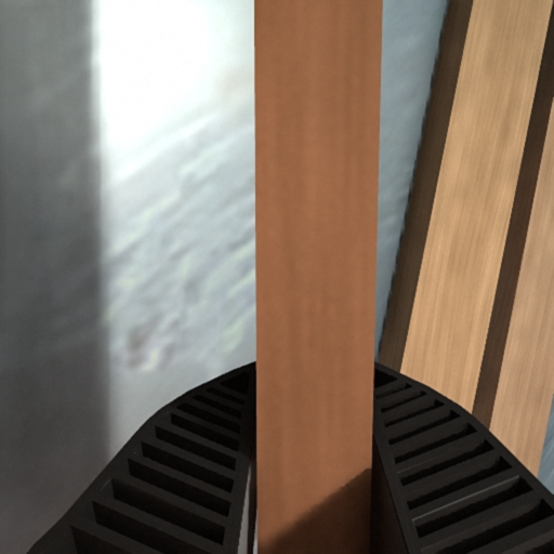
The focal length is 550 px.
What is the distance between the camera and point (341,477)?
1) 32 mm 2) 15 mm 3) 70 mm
3
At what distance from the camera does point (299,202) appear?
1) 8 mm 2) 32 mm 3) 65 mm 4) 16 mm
3
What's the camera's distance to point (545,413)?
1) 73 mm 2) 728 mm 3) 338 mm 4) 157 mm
3
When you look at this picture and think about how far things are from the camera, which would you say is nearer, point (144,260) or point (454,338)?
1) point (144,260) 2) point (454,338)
1
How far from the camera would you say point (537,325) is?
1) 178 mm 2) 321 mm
2
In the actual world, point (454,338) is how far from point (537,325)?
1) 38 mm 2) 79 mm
2
